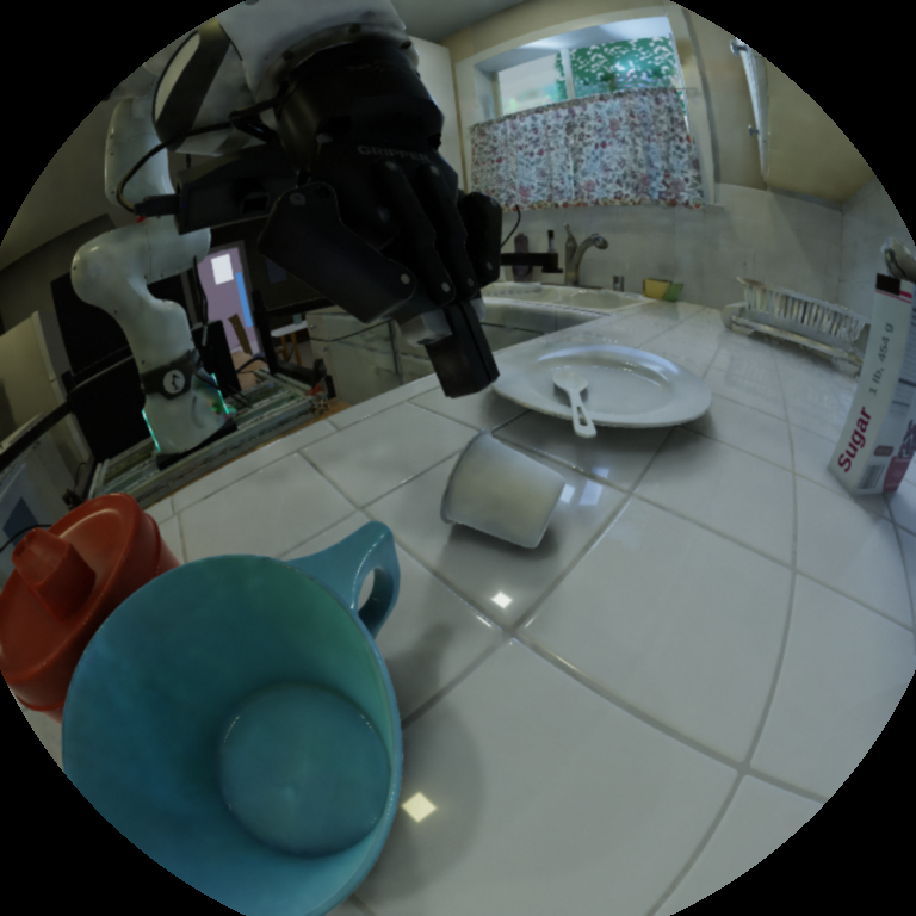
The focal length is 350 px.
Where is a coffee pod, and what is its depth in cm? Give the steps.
Pixel: (474, 487)
Edge pixels: (452, 469), (553, 514)
Span in pixels = sqrt((553 - 452)**2 + (514 - 469)**2) = 111 px
Actual span ~ 4.7 cm
Distance from the camera = focal length * actual span / span in pixels = 350 * 4.7 / 111 = 14.8 cm
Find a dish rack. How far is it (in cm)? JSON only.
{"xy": [800, 311], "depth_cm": 43.7}
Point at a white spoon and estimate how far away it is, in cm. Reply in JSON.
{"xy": [575, 383], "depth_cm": 30.2}
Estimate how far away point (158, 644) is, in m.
0.07
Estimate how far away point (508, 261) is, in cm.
58.3
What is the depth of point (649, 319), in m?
0.64
